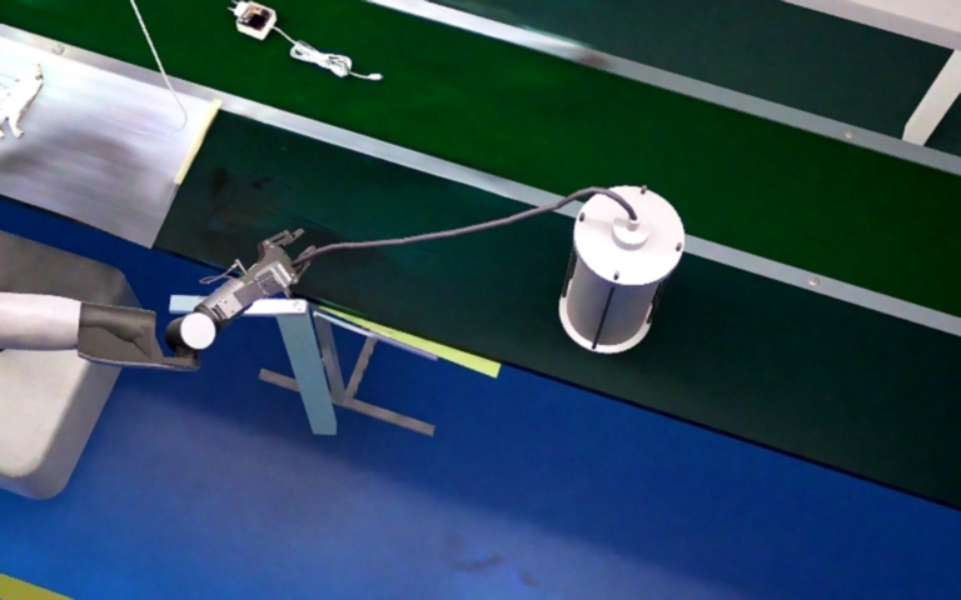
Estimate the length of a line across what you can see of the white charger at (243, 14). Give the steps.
Actual span ~ 10.2 cm
Edge pixels: (227, 8), (272, 27)
Span in the image = sqrt((272 - 227)**2 + (27 - 8)**2) = 49 px
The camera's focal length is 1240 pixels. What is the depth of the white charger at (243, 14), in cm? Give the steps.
Depth = focal length * actual span / span in the image = 1240 * 10.2 / 49 = 258.1 cm
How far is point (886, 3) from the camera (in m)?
1.249
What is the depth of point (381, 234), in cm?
230.8
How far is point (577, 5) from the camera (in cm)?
252.7
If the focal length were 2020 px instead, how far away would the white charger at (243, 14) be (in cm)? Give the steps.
Depth = focal length * actual span / span in the image = 2020 * 10.2 / 49 = 420.5 cm
